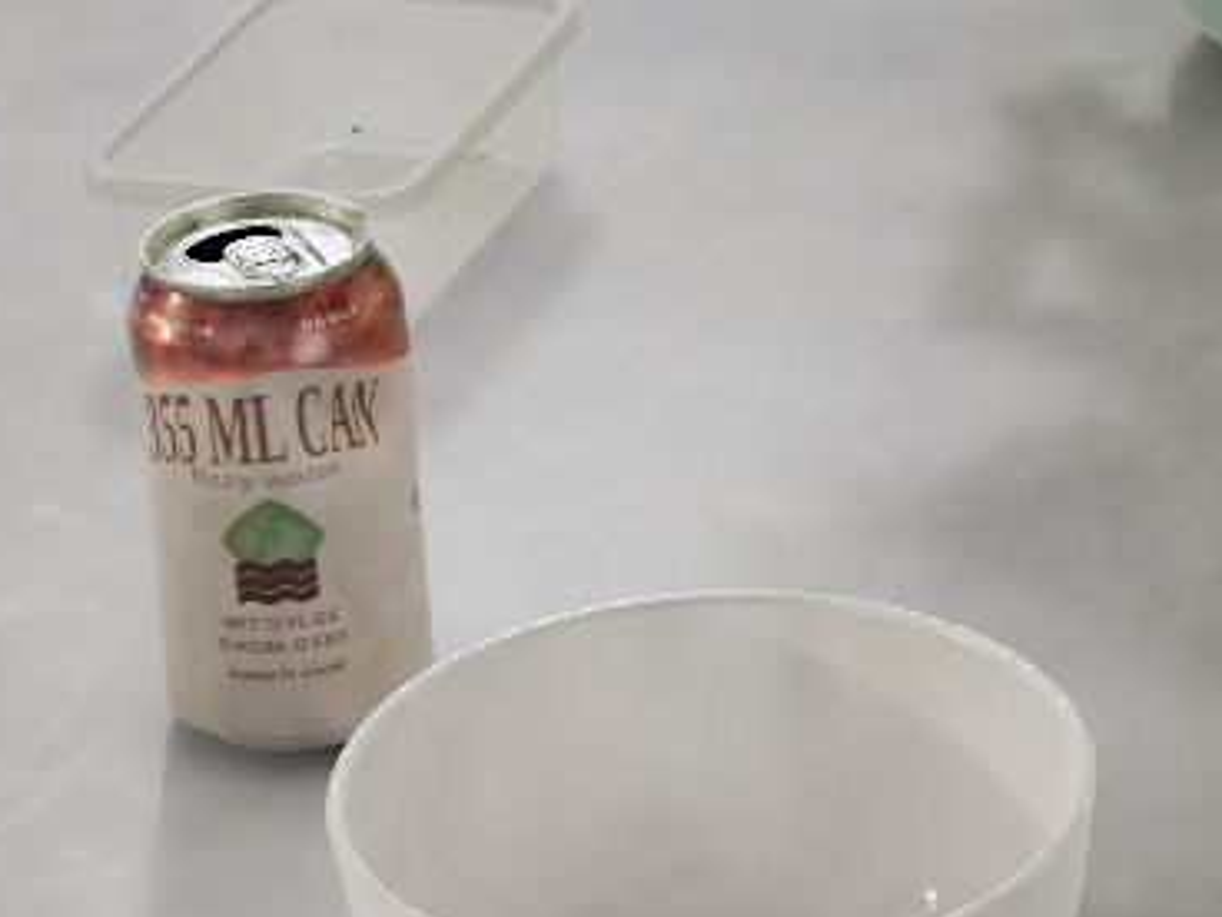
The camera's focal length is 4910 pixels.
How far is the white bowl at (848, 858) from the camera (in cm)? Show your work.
Real size ≈ 14.3 cm
Edge pixels: (349, 907), (1079, 907)
Apparent size = 1079 - 349 = 730 px
Distance from the camera = focal length · real size / apparent size = 4910 · 14.3 / 730 = 96.2 cm
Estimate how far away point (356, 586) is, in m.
1.15
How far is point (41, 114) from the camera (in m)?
1.54
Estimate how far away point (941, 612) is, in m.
1.21
